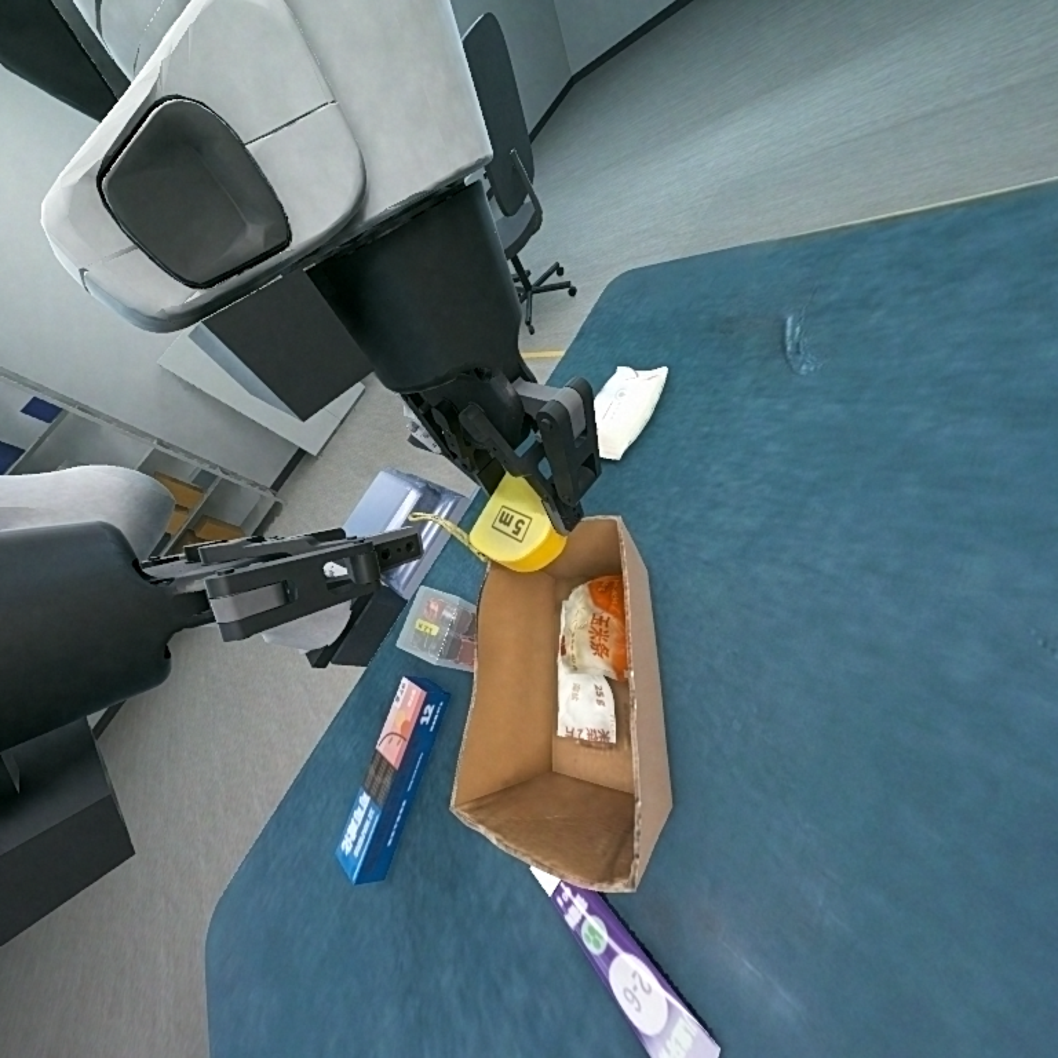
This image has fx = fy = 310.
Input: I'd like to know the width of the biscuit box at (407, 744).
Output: Around 6.9cm
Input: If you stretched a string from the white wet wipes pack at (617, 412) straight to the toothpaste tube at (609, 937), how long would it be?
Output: Around 57.1cm
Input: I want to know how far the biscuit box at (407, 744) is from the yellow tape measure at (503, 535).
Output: Around 35.2cm
